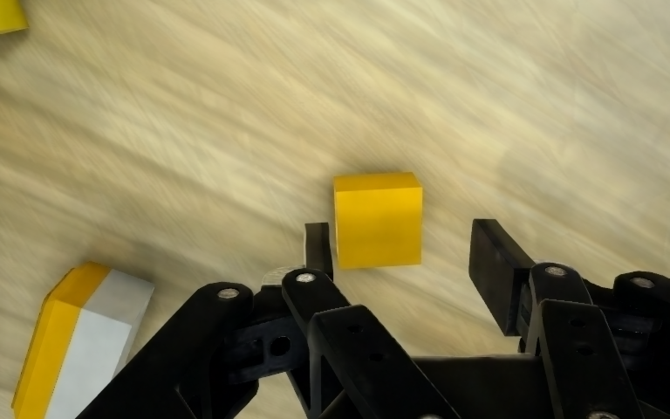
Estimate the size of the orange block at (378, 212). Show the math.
Actual size ≈ 3.6 cm
Opposite edges: (376, 173), (381, 267)
Size in the image = √((381 - 376)² + (267 - 173)²) = 94 px
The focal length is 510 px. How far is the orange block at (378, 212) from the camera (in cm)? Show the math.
Distance = focal length × actual size / size in the image = 510 × 3.6 / 94 = 19.5 cm
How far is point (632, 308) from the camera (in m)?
0.12
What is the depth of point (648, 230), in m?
0.22
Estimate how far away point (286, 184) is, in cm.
20.9
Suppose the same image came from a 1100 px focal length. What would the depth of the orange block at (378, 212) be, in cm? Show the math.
Distance = focal length × actual size / size in the image = 1100 × 3.6 / 94 = 42.1 cm
